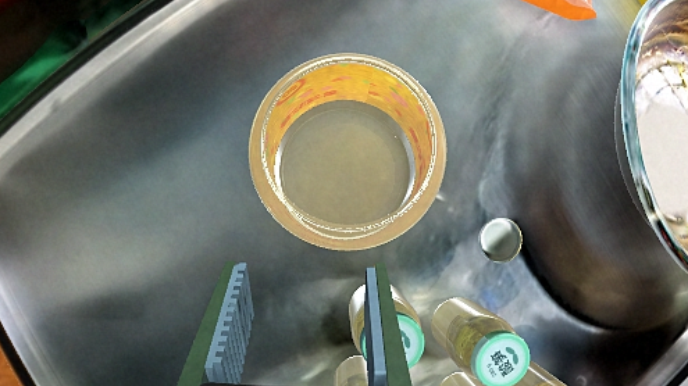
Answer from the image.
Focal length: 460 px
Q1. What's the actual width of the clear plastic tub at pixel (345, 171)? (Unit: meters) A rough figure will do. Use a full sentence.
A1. The true width of the clear plastic tub at pixel (345, 171) is 0.14 meters.

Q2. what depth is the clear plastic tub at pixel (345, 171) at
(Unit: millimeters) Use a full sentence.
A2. The clear plastic tub at pixel (345, 171) sits 518 millimeters from the camera.

